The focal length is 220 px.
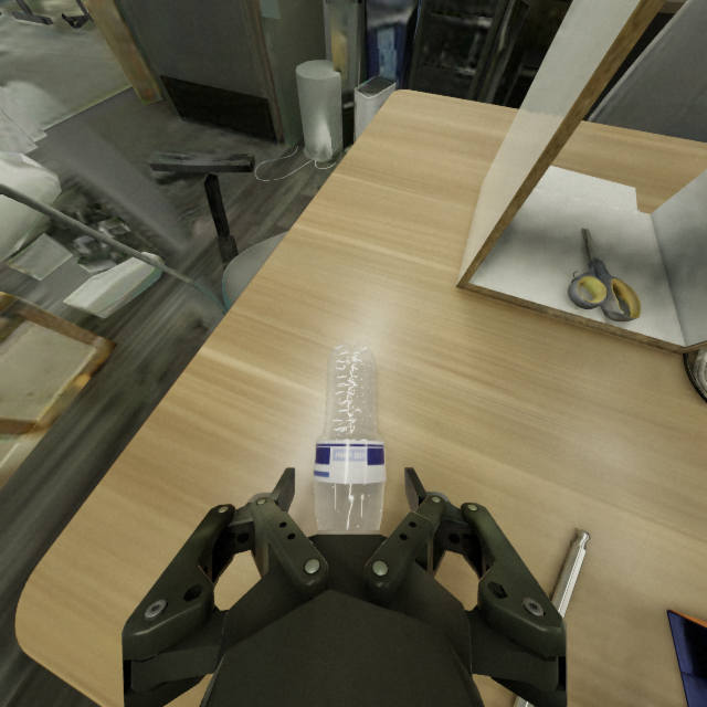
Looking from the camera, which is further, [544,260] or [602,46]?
[544,260]

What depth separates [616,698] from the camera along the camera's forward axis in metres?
0.176

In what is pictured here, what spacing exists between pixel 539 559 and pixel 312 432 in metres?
0.254

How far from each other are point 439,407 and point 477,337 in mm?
120

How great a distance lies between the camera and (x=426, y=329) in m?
0.313

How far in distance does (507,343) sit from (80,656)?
0.527 m

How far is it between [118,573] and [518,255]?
620 millimetres

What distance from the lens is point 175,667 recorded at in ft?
0.227

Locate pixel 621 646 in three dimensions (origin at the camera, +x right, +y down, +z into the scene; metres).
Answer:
(0.229, 0.251, 0.188)

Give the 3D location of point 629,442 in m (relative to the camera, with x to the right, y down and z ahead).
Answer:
(0.321, 0.104, 0.256)

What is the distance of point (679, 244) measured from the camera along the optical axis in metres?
0.339

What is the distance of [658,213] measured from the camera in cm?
38.9

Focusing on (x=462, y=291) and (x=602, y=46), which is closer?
(x=602, y=46)

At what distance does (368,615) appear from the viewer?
53 mm

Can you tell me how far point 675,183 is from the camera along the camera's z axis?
47.4 centimetres

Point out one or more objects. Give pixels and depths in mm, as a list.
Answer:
- clear plastic water bottle (359,465): 181 mm
- scissors (604,295): 301 mm

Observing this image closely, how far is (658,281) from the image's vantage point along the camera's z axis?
0.337 meters

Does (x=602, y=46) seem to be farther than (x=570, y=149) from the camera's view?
No
